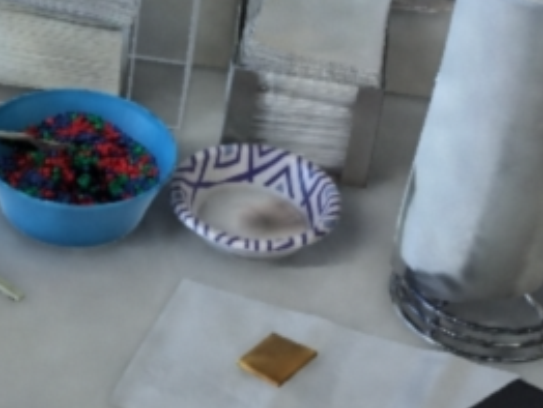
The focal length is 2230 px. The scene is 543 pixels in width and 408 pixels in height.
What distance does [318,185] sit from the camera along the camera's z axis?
6.493 feet

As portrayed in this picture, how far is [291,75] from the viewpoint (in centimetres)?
197.8

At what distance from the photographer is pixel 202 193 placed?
1985 millimetres

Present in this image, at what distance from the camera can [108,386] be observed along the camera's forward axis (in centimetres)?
178.2

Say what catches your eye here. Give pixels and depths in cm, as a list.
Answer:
- paper towel roll [525,27]: 171.6 cm
- flat white paper sheet [193,363]: 181.2 cm
- patterned paper bowl [224,208]: 198.5 cm

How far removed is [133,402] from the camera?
1.767 meters

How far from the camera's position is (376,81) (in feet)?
6.484

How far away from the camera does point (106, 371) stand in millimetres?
1795
